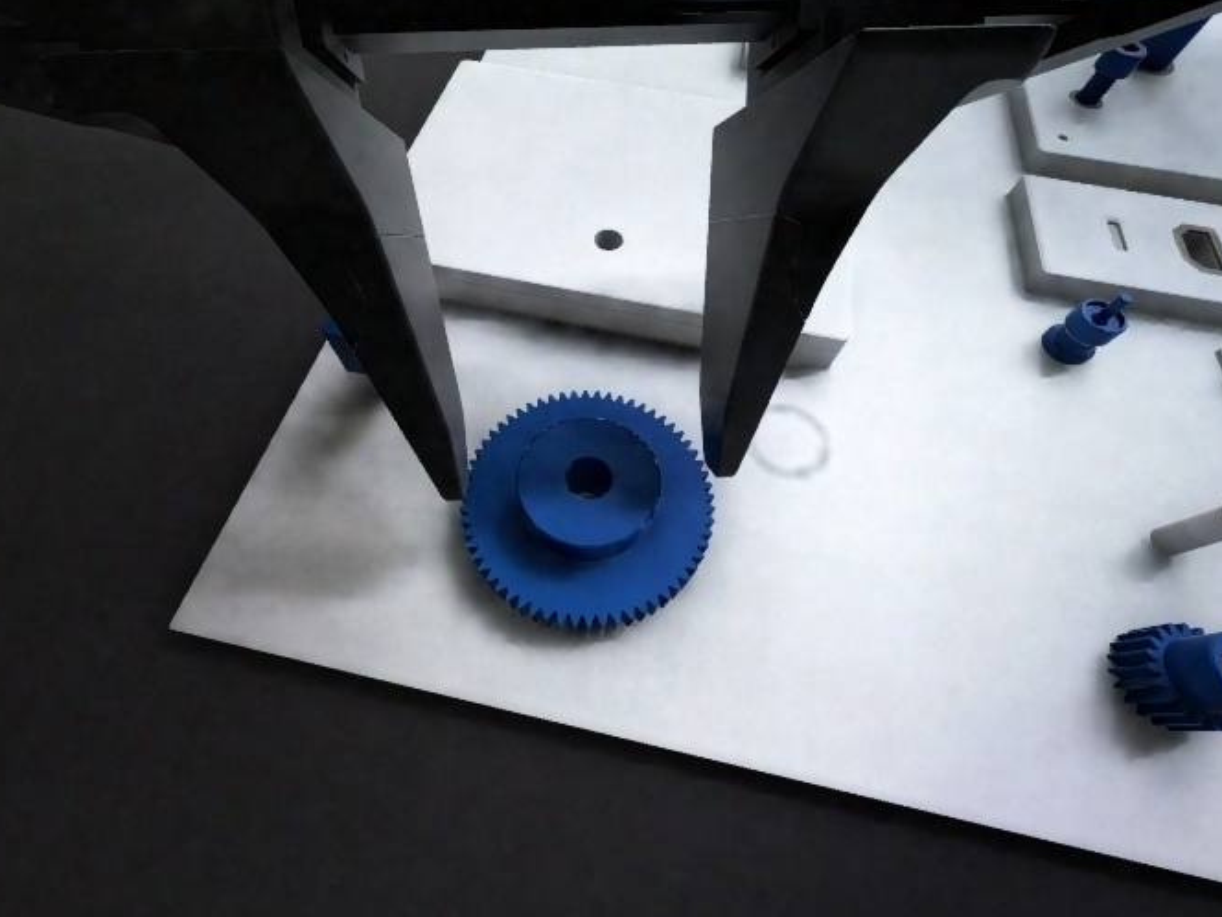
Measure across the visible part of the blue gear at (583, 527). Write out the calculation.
Actual size: about 6.1 cm
Opposite edges: (564, 627), (610, 397)
Size in pixels = sqrt((610 - 564)^2 + (627 - 397)^2) = 235 px
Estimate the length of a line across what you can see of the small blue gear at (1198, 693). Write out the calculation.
Actual size: about 2.2 cm
Opposite edges: (1198, 628), (1198, 731)
Size in pixels = 731 - 628 = 103 px
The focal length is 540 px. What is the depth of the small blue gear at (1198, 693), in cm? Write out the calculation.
Distance from the camera = focal length * actual size / size in pixels = 540 * 2.2 / 103 = 11.5 cm
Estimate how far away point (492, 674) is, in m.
0.125
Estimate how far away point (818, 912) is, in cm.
11.2
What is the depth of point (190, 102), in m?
0.064
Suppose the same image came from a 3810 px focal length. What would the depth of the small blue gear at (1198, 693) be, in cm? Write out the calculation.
Distance from the camera = focal length * actual size / size in pixels = 3810 * 2.2 / 103 = 81.4 cm
